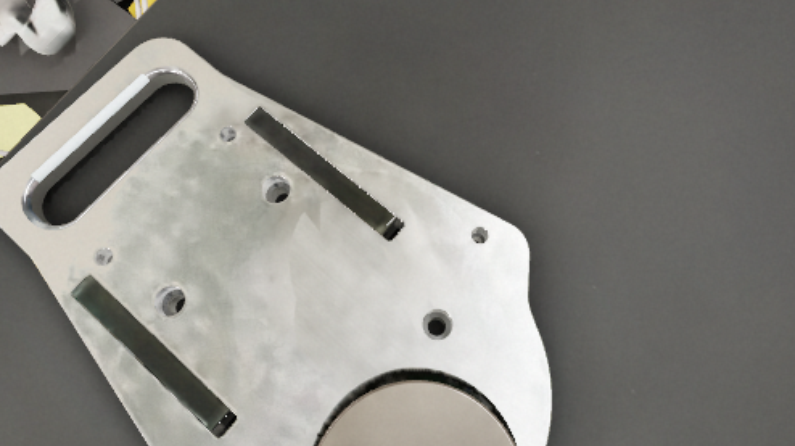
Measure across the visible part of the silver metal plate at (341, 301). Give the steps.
True span: about 17.2 cm
Edges: (125, 409), (447, 190)
Span in the image = sqrt((447 - 125)^2 + (409 - 190)^2) = 389 px
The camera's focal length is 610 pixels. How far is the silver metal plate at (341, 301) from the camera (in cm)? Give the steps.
Distance from the camera = focal length * true span / span in the image = 610 * 17.2 / 389 = 27.0 cm
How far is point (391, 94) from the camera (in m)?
0.334
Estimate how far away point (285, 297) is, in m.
0.278
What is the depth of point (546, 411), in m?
0.264
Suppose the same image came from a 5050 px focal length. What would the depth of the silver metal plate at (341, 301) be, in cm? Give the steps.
Distance from the camera = focal length * true span / span in the image = 5050 * 17.2 / 389 = 223.3 cm
